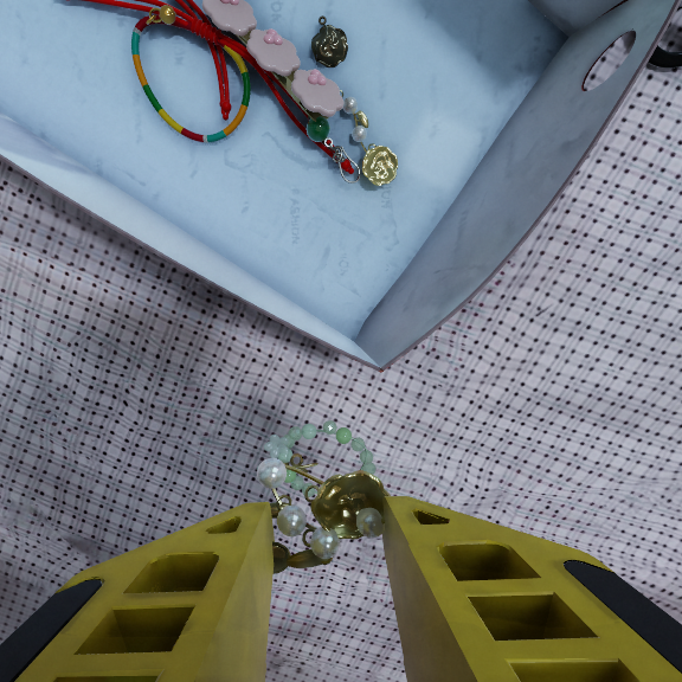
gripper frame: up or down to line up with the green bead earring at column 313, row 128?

up

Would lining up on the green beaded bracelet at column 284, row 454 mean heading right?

no

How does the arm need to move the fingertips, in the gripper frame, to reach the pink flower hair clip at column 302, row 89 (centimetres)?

left 0.7cm, up 9.7cm and forward 11.8cm

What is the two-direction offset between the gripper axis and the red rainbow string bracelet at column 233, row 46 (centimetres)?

left 3.5cm and up 11.5cm

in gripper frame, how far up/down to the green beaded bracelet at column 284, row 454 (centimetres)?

down 6.5cm

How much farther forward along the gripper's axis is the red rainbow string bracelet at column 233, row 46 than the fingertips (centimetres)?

13.3cm

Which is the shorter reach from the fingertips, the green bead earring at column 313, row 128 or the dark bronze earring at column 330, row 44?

the green bead earring

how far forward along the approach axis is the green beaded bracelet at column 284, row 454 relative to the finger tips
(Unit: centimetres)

10.5cm

